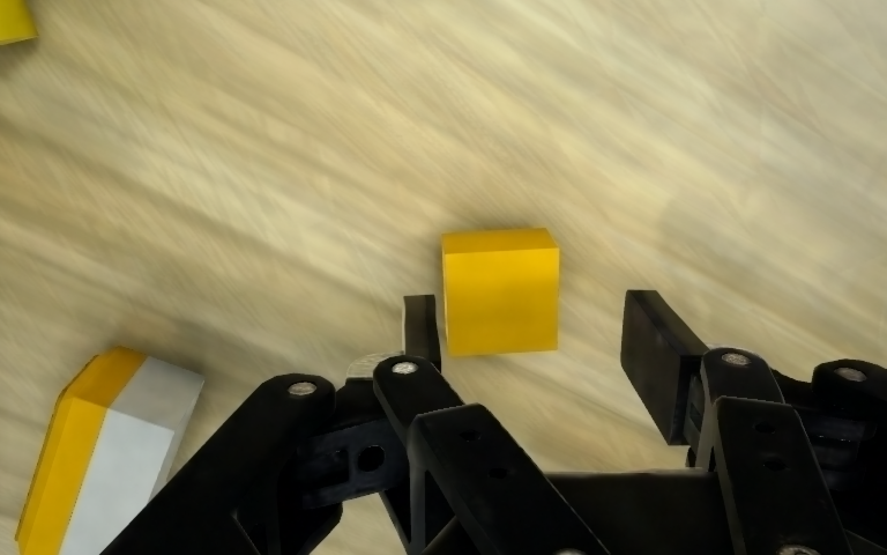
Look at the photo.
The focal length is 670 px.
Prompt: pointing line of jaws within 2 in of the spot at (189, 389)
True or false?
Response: False

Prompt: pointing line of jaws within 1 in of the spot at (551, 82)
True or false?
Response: False

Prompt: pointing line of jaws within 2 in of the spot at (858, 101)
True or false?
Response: False

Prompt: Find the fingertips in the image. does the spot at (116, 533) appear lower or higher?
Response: Lower

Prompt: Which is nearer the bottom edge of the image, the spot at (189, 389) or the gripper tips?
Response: The spot at (189, 389)

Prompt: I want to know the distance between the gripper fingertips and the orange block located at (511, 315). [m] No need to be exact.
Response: About 0.02 m

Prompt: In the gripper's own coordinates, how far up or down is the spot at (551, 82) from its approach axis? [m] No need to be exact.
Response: 0.06 m up

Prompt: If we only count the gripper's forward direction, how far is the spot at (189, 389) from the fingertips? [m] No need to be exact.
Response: About 0.03 m

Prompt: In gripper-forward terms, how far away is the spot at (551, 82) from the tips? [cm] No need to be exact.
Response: About 4 cm

